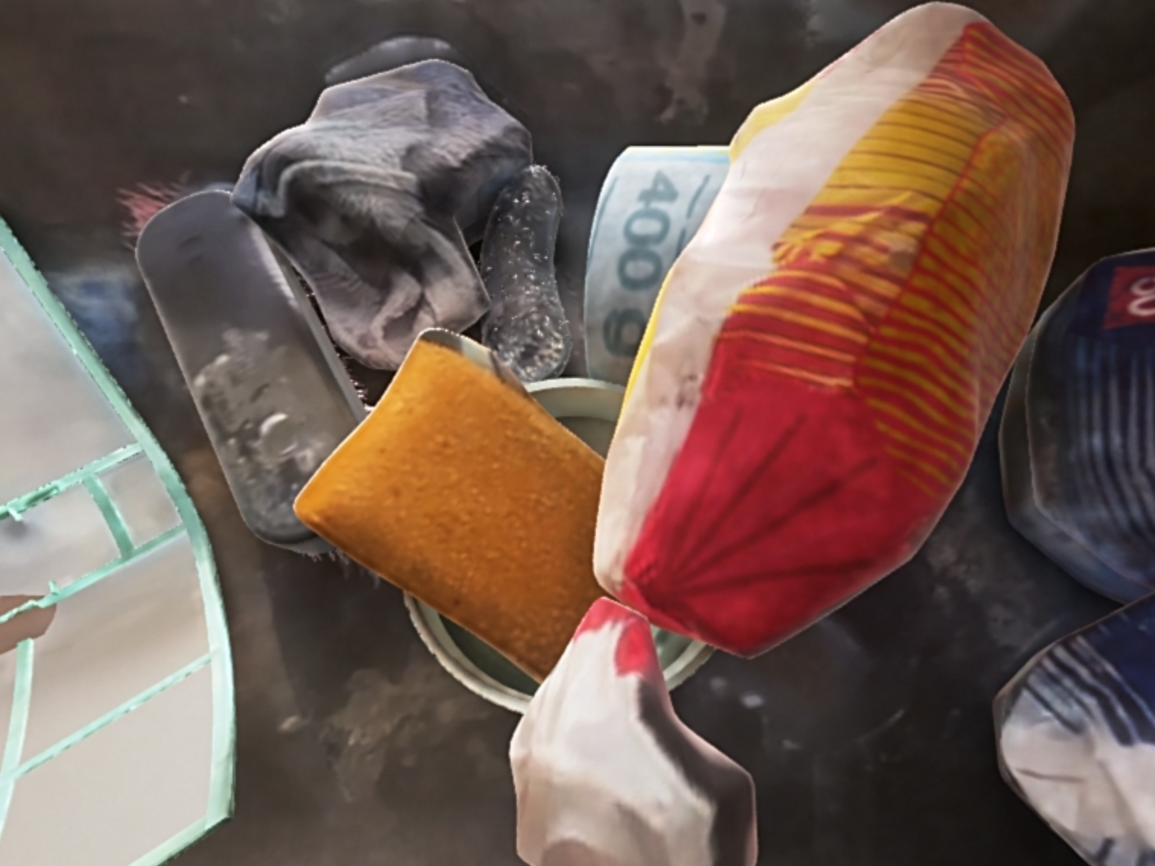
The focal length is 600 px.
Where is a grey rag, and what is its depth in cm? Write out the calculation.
Location: (338, 193)
Edge pixels: (323, 92), (487, 311)
Apparent size = √((487 - 323)² + (311 - 92)²) = 274 px
Physical size ≈ 12.1 cm
Distance = focal length × physical size / apparent size = 600 × 12.1 / 274 = 26.5 cm
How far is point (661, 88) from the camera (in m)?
0.320
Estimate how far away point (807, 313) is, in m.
0.170
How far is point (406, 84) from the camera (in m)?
0.278
